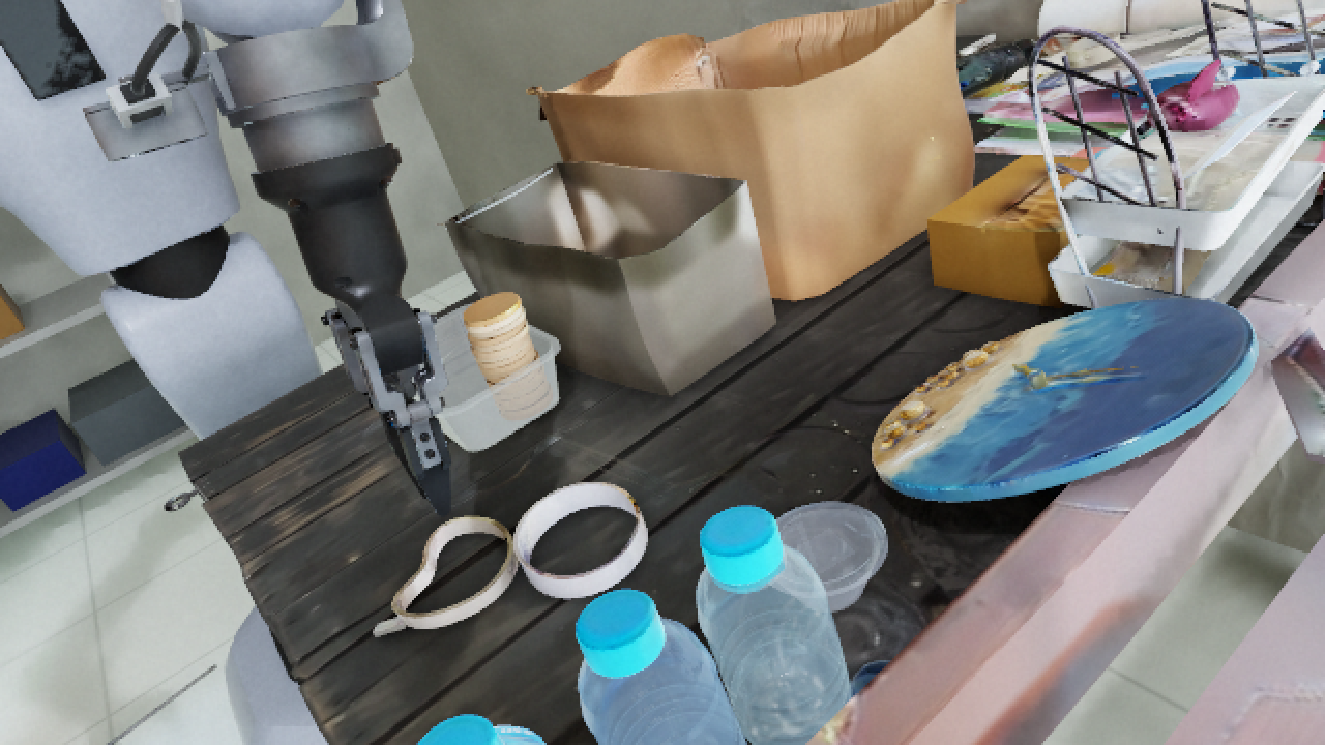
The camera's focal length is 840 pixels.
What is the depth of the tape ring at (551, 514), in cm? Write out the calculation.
Physical size ~ 7.9 cm
Edge pixels: (524, 568), (639, 510)
Size in pixels = sqrt((639 - 524)**2 + (568 - 510)**2) = 129 px
Depth = focal length * physical size / size in pixels = 840 * 7.9 / 129 = 51.4 cm
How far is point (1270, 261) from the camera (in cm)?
59.8
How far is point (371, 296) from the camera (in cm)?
41.2
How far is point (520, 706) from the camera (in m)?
0.44
